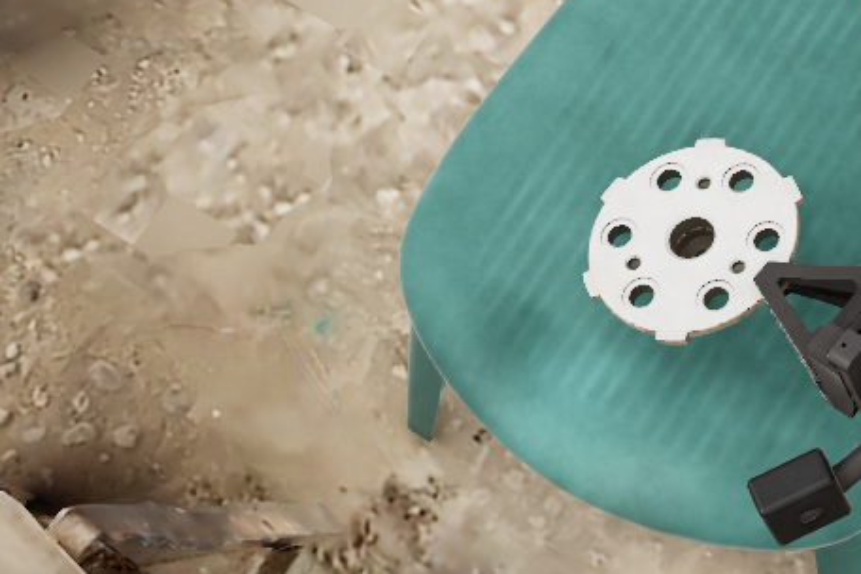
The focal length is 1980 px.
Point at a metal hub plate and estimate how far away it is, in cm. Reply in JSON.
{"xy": [690, 214], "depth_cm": 110.6}
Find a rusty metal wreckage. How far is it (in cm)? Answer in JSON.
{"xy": [29, 554], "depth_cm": 109.0}
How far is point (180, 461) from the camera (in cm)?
156.0
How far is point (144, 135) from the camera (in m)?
1.680
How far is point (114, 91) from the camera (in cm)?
170.0
